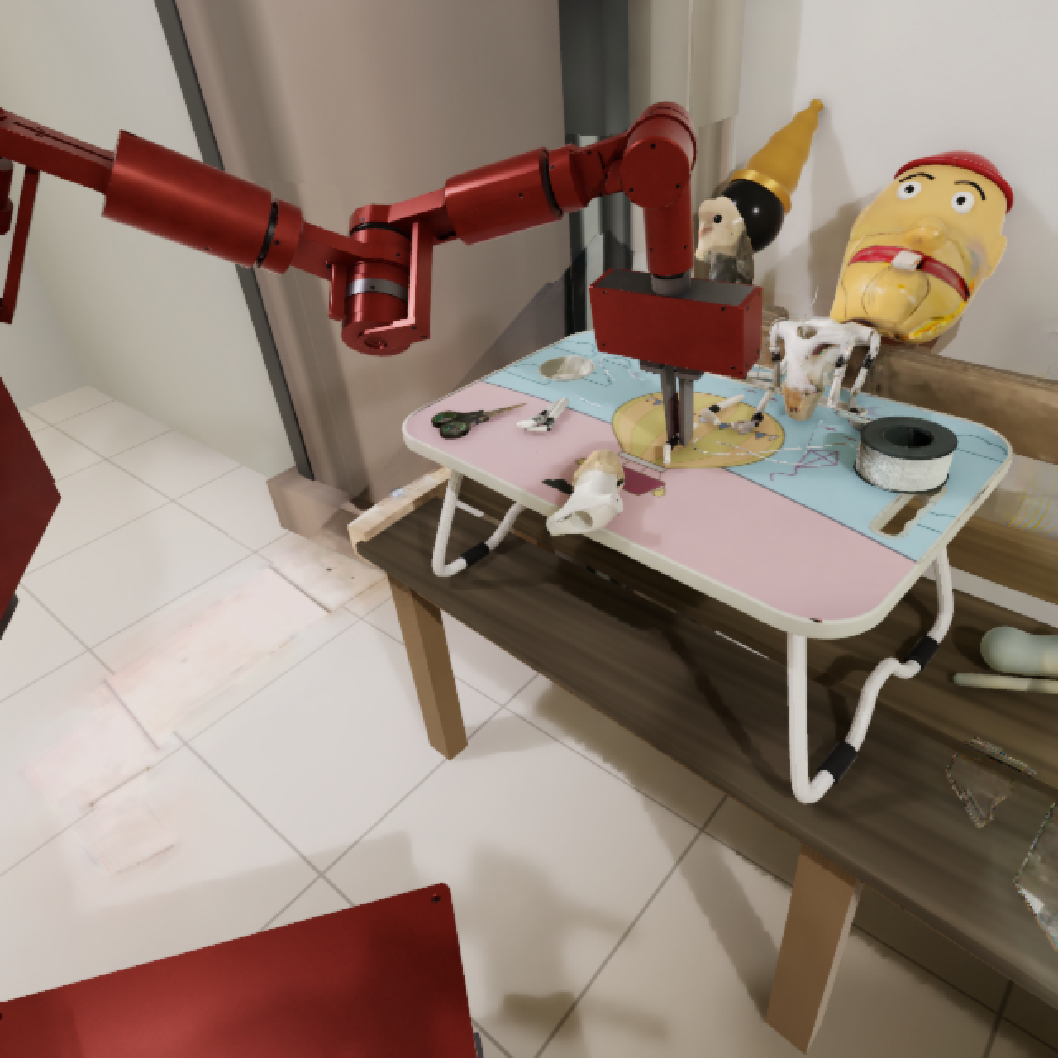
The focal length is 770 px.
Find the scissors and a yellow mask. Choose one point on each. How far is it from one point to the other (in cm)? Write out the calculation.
Scissors: at (478, 419), depth ~ 93.6 cm
Yellow mask: at (891, 281), depth ~ 87.5 cm
Gap across the image ~ 49.6 cm
Depth gap = 93.6 - 87.5 = 6.1 cm
Total distance = sqrt(gap across the image**2 + depth gap**2) = sqrt(49.6**2 + 6.1**2) = 50.0 cm
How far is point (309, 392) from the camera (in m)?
1.872
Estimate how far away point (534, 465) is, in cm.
85.1
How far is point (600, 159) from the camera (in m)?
0.642
